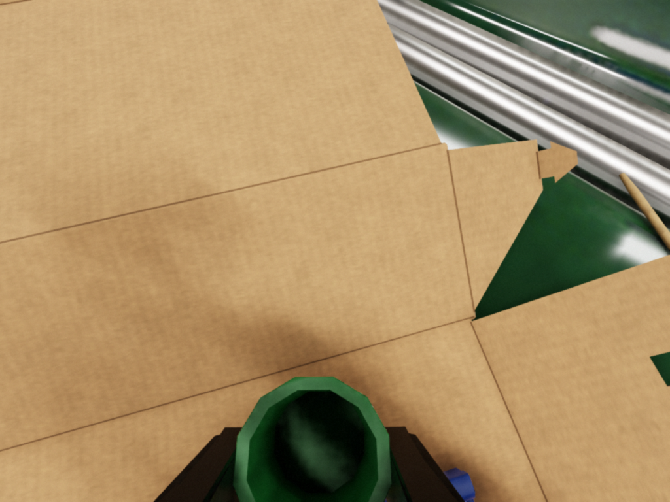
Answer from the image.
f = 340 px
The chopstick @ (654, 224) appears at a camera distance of 0.212 meters.
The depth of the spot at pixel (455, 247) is 0.183 meters.
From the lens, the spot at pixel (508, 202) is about 0.180 meters away.
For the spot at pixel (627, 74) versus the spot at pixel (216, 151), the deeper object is the spot at pixel (627, 74).
